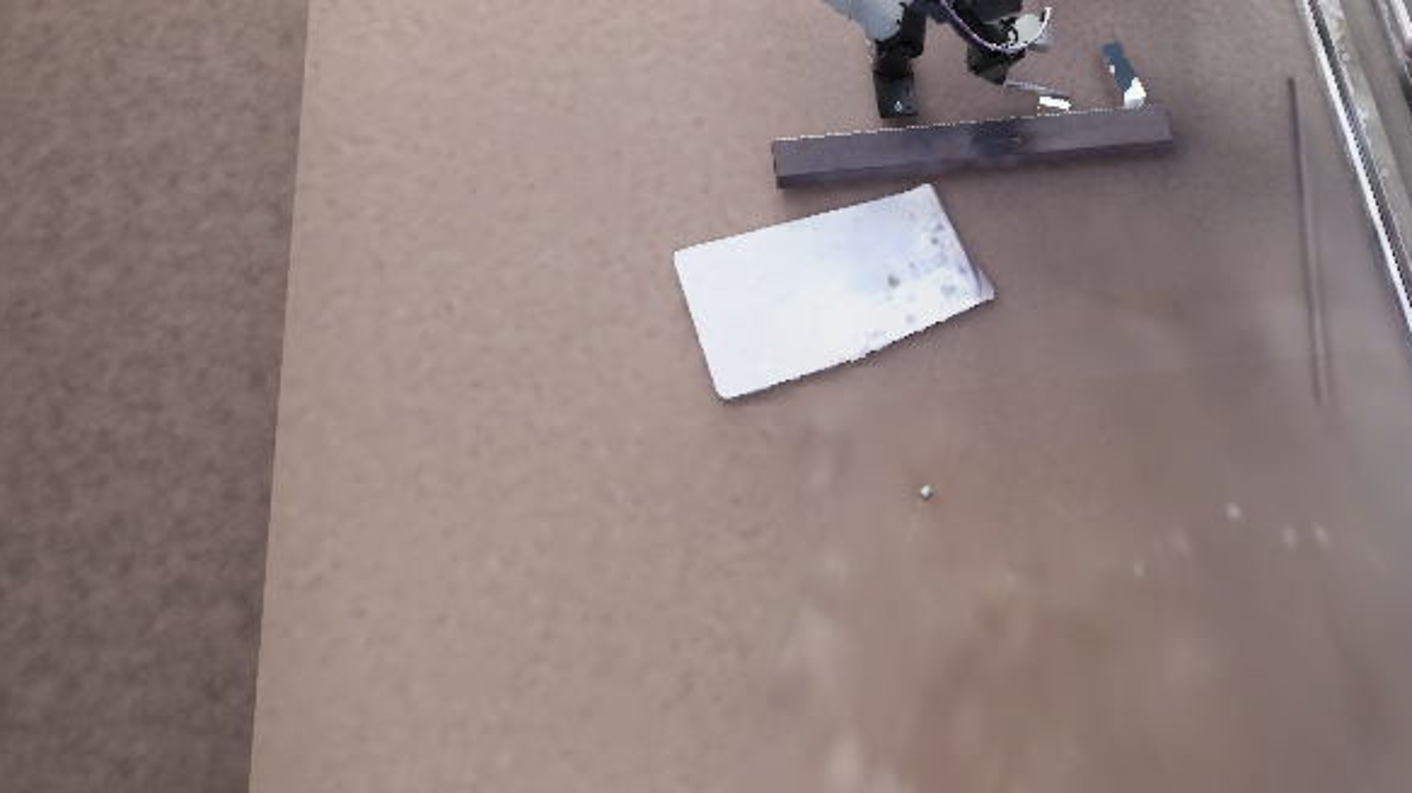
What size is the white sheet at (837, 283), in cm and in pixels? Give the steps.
Real size ≈ 44.9 cm
Opposite edges: (696, 328), (960, 244)
Apparent size = √((960 − 696)² + (328 − 244)²) = 277 px
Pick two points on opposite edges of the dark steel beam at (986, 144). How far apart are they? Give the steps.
Real size ≈ 67.2 cm
Opposite edges: (774, 164), (1167, 128)
Apparent size = √((1167 − 774)² + (164 − 128)²) = 395 px
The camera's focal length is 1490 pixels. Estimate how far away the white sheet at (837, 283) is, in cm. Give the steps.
Depth = focal length × real size / apparent size = 1490 × 44.9 / 277 = 241.5 cm
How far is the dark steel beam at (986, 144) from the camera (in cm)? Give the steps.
Depth = focal length × real size / apparent size = 1490 × 67.2 / 395 = 253.5 cm
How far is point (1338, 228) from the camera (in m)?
2.513
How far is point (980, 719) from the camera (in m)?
2.083
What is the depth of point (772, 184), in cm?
249.2
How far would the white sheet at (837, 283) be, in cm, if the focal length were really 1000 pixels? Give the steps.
Depth = focal length × real size / apparent size = 1000 × 44.9 / 277 = 162.1 cm
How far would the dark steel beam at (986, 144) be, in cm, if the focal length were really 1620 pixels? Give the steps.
Depth = focal length × real size / apparent size = 1620 × 67.2 / 395 = 275.6 cm
